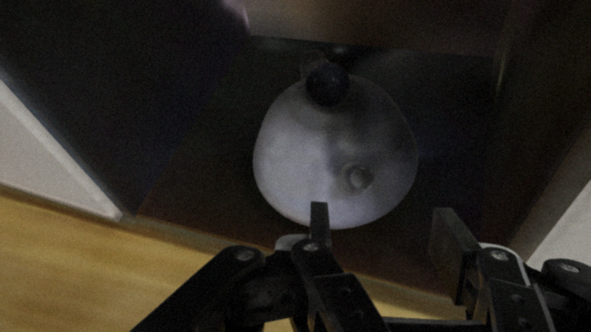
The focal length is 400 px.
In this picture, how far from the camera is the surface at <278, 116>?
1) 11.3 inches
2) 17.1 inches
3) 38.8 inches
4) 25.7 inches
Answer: 1) 11.3 inches
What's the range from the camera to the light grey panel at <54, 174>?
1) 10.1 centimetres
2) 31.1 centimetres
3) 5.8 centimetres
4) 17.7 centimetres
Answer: 2) 31.1 centimetres
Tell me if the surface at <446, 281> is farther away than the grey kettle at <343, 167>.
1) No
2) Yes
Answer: 1) No
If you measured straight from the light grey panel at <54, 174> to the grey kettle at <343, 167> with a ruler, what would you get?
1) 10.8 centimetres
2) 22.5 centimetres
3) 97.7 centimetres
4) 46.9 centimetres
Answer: 2) 22.5 centimetres
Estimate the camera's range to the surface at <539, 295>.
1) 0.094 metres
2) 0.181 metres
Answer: 1) 0.094 metres
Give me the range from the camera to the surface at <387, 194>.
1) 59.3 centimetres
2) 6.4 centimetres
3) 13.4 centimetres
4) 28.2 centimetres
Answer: 4) 28.2 centimetres
